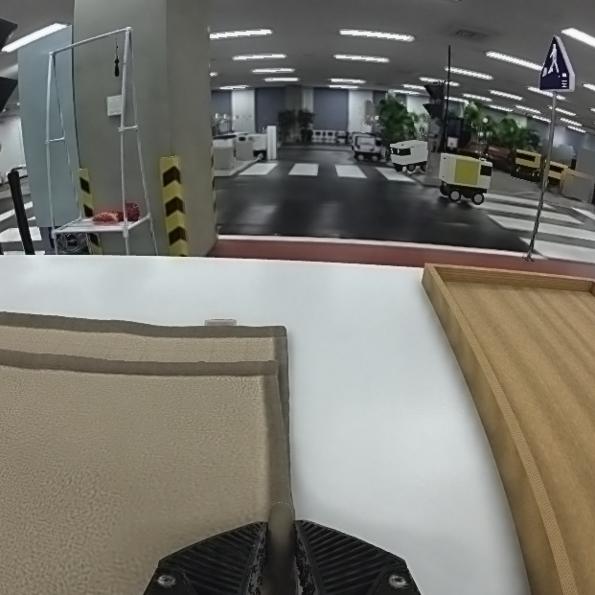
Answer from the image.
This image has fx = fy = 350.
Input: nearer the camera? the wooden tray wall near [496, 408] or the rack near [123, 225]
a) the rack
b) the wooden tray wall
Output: b
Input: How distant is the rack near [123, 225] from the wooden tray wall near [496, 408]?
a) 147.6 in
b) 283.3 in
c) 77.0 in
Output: c
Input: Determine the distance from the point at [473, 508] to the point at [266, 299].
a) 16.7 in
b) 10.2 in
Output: b
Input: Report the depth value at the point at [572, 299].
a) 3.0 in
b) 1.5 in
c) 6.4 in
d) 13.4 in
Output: d
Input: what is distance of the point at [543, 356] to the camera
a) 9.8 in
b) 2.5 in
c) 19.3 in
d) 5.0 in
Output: a
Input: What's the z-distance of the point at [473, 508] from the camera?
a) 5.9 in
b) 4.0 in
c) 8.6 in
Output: a
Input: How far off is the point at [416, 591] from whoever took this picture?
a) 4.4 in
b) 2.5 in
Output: b
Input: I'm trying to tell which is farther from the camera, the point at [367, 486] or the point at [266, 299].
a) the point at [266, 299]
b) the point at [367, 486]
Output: a
